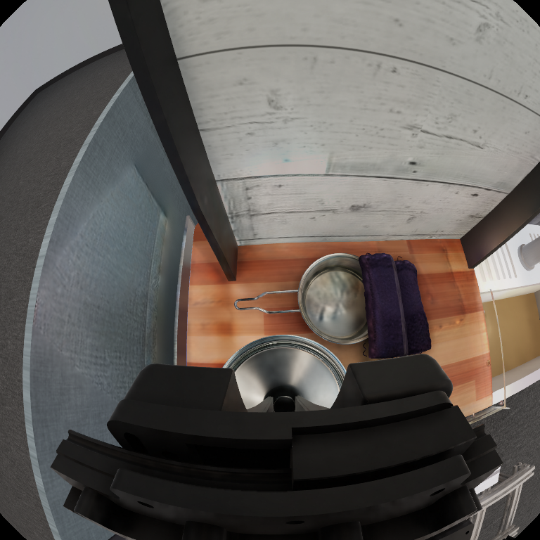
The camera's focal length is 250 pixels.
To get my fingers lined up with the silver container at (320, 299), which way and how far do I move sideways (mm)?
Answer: right 46 mm
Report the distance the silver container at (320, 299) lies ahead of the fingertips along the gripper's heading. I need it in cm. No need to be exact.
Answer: 14 cm
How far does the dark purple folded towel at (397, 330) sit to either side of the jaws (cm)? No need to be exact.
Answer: right 12 cm
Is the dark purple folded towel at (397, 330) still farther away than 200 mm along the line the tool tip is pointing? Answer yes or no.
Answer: no
